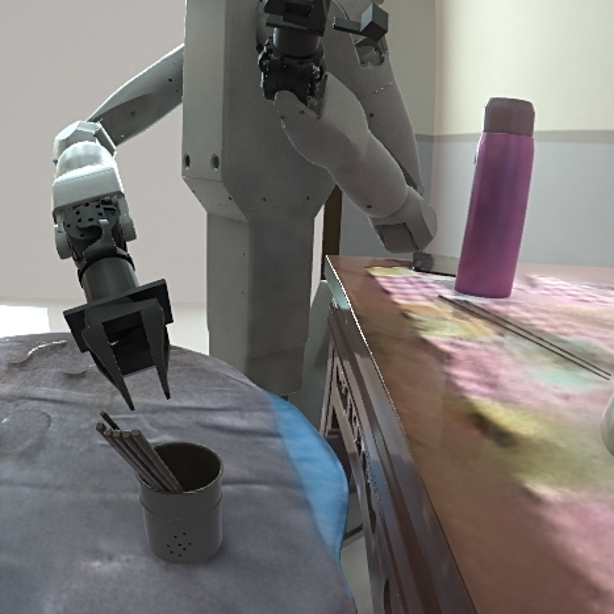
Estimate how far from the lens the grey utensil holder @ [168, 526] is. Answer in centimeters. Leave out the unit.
40.2
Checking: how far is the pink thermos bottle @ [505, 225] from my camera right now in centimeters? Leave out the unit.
59.2
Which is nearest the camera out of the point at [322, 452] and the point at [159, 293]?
point at [159, 293]
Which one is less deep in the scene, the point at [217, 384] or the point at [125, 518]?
point at [125, 518]
